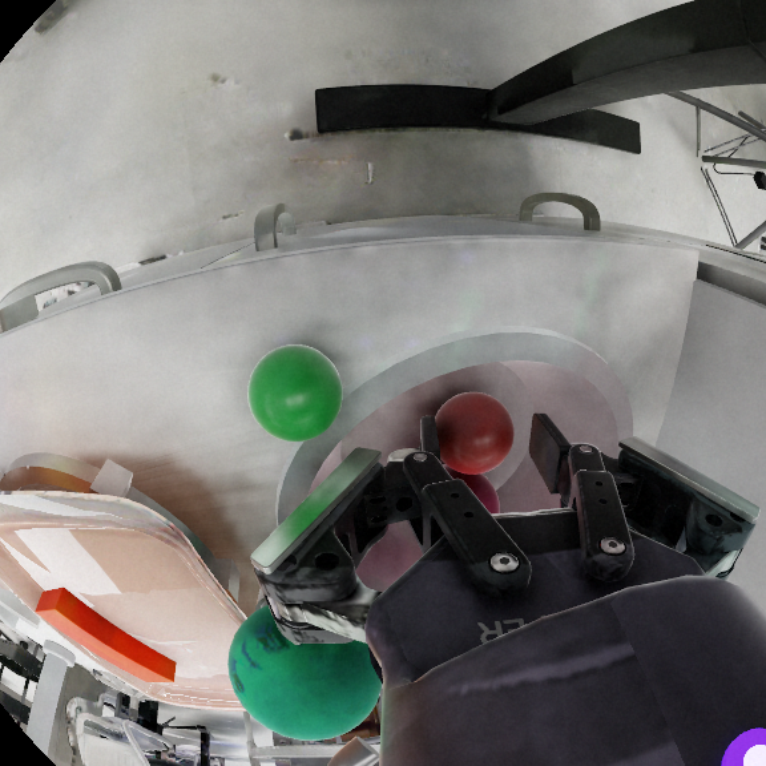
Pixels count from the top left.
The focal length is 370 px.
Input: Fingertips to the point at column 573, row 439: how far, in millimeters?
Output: approximately 56 mm
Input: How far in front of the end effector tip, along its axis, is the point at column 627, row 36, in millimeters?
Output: approximately 101 mm
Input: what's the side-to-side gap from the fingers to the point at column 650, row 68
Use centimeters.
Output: 16.7 cm right
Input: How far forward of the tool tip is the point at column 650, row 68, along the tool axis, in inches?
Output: approximately 3.9 in
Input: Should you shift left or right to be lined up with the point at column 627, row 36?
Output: right
